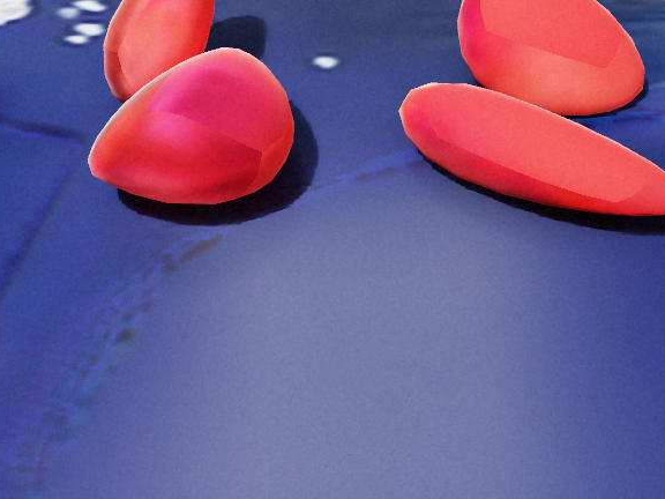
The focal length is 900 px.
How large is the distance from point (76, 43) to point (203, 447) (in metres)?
0.23

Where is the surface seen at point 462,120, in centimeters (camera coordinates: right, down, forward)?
(4.5, -4.5, 31.5)

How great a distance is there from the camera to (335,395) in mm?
281

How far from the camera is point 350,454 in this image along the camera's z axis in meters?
0.27

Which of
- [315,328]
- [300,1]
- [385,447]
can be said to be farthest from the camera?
[300,1]

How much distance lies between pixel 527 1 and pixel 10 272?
0.710 feet

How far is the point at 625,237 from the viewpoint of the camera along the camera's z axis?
0.31 m

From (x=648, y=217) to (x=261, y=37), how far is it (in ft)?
0.62

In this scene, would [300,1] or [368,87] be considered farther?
[300,1]

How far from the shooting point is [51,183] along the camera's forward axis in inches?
14.18

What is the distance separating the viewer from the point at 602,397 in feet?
0.89

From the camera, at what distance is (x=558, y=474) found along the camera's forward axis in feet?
0.84

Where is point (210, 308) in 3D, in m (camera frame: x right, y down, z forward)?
(-0.042, 0.020, 0.309)

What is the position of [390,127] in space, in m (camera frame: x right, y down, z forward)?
(0.023, -0.048, 0.359)

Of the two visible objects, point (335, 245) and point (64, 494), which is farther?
point (335, 245)

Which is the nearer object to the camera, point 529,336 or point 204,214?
point 529,336

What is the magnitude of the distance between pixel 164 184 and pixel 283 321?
0.206ft

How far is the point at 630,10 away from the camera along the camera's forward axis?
39.1 cm

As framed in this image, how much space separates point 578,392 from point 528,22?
144mm

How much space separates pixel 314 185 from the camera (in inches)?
13.49

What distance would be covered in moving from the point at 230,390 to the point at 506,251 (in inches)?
4.14

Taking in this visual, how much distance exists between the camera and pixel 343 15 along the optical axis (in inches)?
16.24

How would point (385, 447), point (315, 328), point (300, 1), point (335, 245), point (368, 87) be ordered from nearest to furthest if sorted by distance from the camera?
point (385, 447) → point (315, 328) → point (335, 245) → point (368, 87) → point (300, 1)
